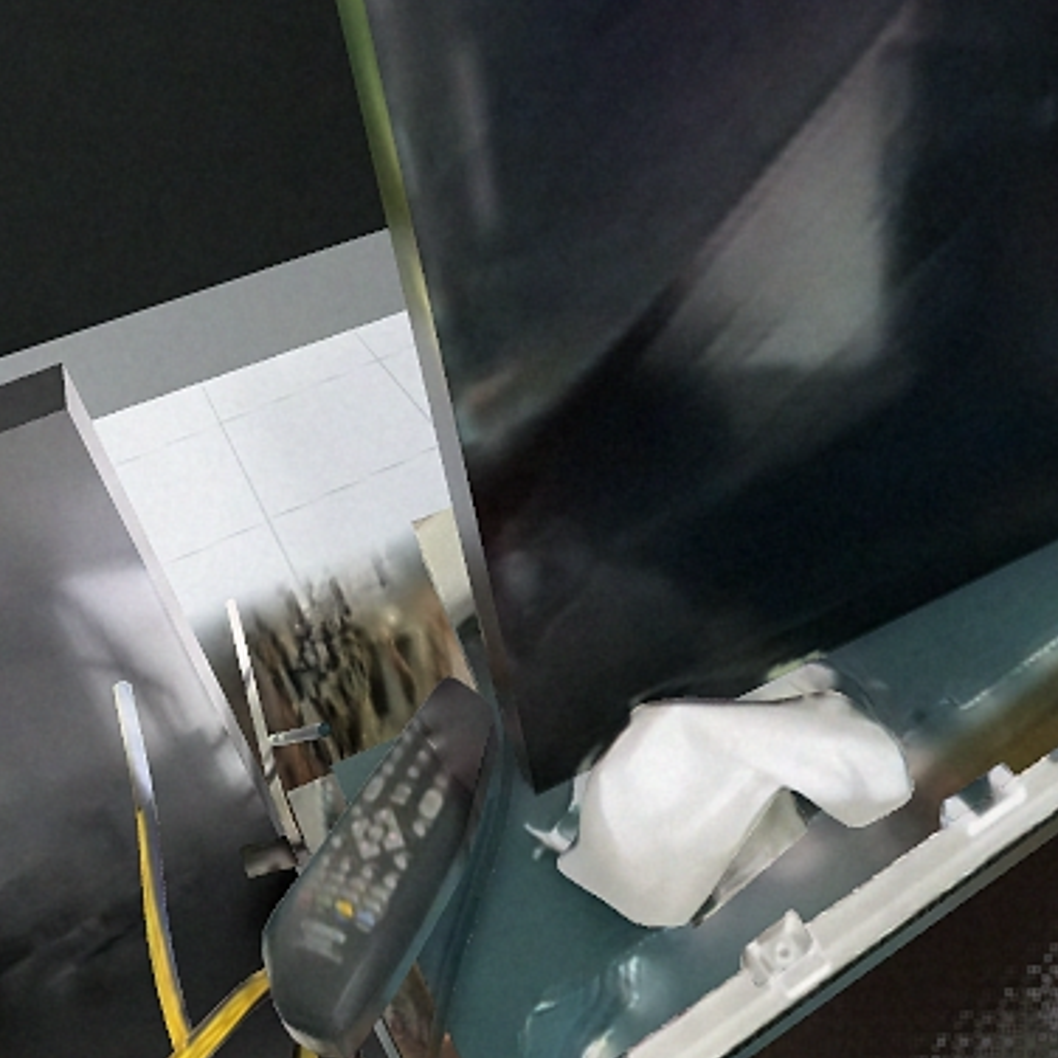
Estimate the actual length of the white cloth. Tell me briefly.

I'd guess 154 mm.

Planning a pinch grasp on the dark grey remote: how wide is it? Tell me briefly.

Approximately 63 mm.

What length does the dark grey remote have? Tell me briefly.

Around 169 mm long.

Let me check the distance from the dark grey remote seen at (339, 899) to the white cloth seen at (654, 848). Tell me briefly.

roughly 143 mm

